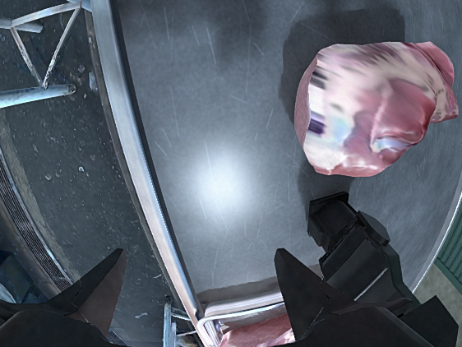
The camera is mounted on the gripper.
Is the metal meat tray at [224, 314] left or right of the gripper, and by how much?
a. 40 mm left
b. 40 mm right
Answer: b. 40 mm right
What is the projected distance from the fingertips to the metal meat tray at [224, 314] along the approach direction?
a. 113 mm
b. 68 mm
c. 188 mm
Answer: a. 113 mm
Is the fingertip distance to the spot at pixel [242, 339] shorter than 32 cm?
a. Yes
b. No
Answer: b. No
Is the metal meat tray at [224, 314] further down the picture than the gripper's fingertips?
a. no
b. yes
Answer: b. yes
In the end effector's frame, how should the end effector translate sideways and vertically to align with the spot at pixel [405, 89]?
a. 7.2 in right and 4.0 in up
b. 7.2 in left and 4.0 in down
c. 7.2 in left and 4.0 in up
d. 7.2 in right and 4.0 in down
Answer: a. 7.2 in right and 4.0 in up
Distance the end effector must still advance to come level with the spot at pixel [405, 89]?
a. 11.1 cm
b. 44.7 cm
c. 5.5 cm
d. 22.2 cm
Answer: c. 5.5 cm
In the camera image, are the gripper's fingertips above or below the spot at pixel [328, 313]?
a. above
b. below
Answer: a. above
